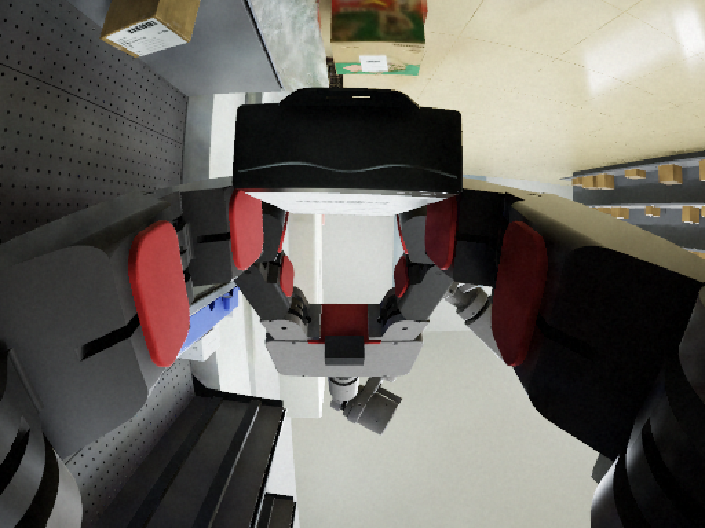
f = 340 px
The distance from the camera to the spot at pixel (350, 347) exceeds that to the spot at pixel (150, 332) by 27.1 cm.
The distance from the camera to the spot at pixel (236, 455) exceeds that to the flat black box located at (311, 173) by 55.1 cm.
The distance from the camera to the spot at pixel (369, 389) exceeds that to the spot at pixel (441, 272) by 29.6 cm.
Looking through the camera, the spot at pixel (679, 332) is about 3.8 cm away.
